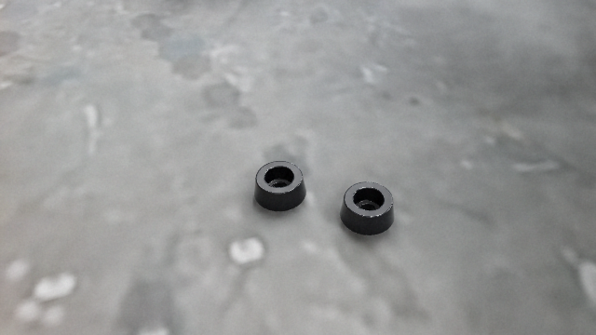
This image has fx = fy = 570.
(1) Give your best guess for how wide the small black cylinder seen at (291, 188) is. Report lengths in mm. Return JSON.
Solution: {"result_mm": 15}
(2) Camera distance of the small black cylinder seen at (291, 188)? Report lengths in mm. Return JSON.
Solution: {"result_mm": 164}
